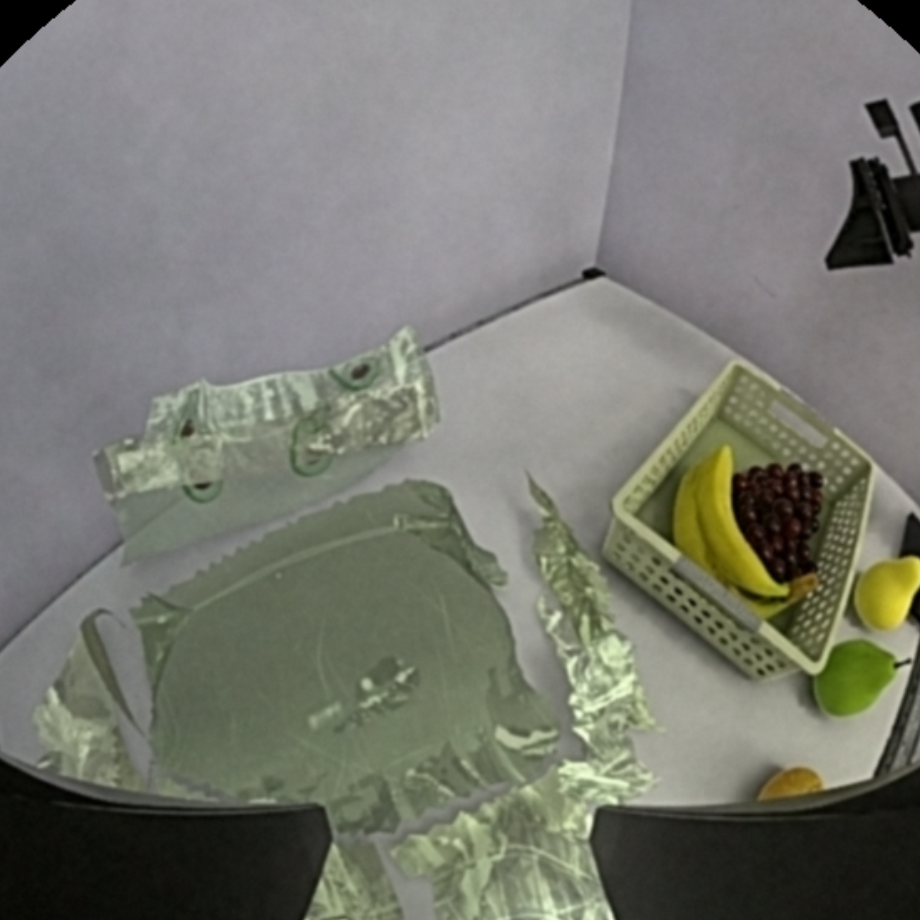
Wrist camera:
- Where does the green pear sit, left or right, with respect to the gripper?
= right
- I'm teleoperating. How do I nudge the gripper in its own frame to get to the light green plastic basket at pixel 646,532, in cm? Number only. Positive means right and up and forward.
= [+12.9, +1.9, +22.9]
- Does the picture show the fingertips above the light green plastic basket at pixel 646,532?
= no
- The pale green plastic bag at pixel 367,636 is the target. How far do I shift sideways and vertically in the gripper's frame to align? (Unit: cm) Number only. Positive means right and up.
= [-7.9, -7.1]
